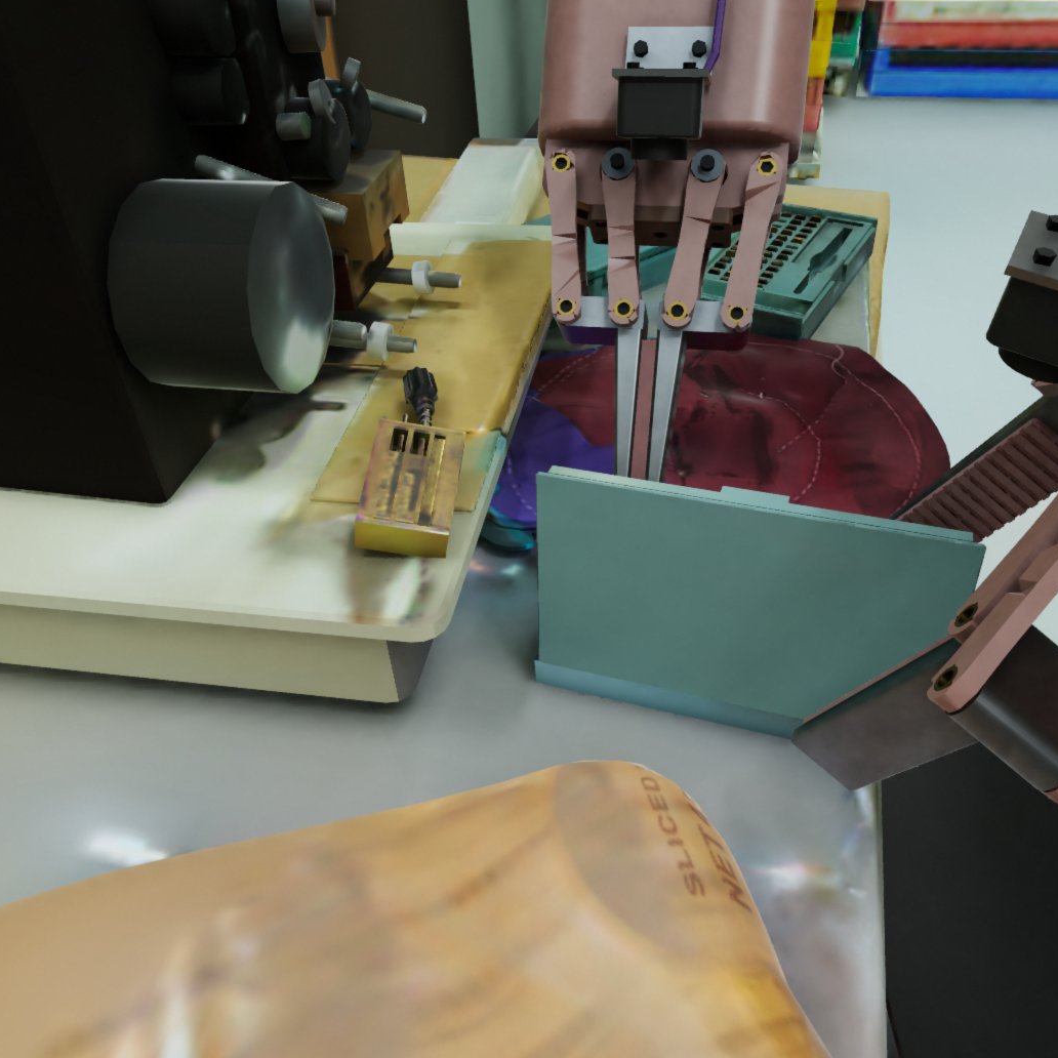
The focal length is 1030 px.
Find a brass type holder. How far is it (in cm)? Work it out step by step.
Location: (424, 505)
Edge pixels: (371, 454), (460, 469)
Size in pixels = sqrt((460 - 371)^2 + (469 - 454)^2) = 90 px
Real size: about 2.6 cm
Distance from the camera = focal length * real size / size in pixels = 1030 * 2.6 / 90 = 29.8 cm
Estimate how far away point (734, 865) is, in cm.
20.7
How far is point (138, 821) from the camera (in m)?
0.30
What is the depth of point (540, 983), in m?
0.17
